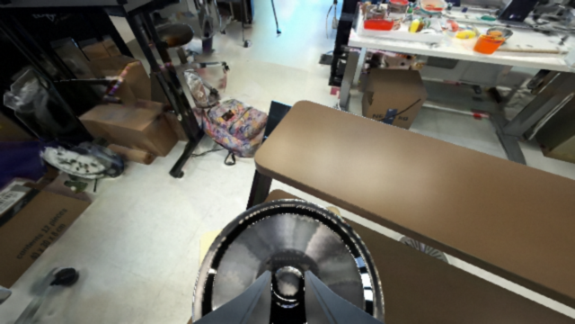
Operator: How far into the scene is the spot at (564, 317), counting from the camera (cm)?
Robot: About 26.8 centimetres from the camera.
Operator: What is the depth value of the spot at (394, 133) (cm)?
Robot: Looks like 29.0 centimetres.
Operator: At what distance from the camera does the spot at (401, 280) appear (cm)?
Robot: Approximately 29.3 centimetres.
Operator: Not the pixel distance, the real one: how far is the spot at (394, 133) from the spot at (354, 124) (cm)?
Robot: The distance is about 5.4 centimetres.
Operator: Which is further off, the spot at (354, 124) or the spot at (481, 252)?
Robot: The spot at (354, 124) is deeper.
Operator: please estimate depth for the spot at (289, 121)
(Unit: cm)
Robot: About 30.4 centimetres from the camera.
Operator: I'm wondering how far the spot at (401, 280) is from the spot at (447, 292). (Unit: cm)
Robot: 5.9 centimetres
